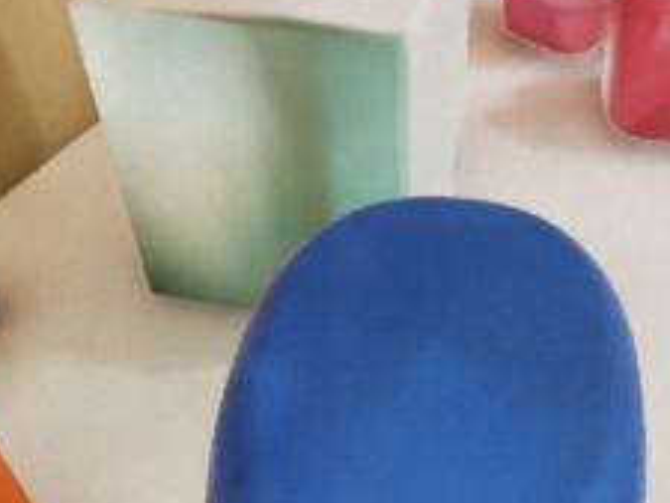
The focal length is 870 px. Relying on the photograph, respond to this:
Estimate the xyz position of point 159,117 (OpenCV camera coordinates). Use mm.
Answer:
(-48, -37, 258)

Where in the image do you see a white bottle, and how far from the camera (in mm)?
(424, 453), 55 mm

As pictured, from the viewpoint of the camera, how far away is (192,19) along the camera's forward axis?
0.23 m

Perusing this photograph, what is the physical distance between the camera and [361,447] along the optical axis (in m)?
0.06

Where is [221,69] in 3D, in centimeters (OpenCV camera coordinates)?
(-2.8, -4.7, 24.0)

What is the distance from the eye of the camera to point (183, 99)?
0.25 meters

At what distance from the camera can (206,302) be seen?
30.2cm

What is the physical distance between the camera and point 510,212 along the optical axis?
0.246 feet

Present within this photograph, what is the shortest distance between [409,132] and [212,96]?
5.4cm

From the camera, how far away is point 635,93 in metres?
0.34

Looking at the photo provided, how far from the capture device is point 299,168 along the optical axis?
0.25 meters

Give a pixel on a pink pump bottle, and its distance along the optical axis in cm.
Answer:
(668,34), 32.5 cm

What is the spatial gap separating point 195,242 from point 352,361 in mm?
228

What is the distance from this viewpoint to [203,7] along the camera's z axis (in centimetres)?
23.8
